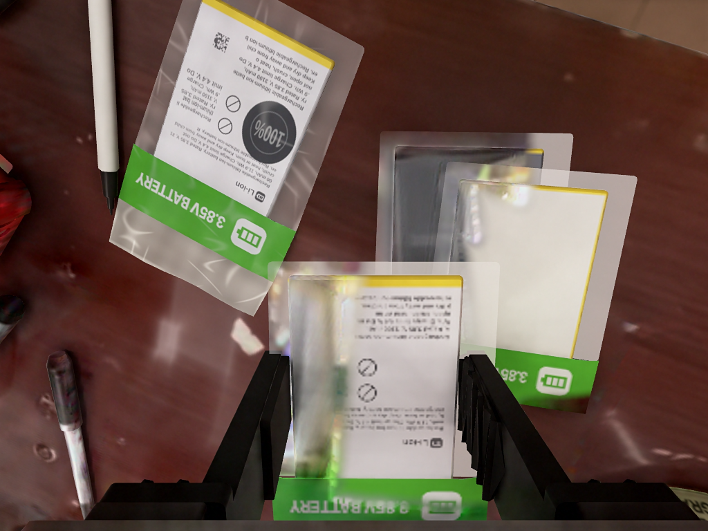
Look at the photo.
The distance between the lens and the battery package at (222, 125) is 24 centimetres.
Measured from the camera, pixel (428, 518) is 20 centimetres away.
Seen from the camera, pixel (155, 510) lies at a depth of 10 centimetres.
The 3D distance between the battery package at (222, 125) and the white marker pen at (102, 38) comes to 7 centimetres.
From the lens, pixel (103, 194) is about 26 centimetres away.
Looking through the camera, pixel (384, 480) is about 19 centimetres away.
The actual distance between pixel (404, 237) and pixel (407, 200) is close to 2 centimetres.
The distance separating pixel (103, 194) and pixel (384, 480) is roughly 20 centimetres.
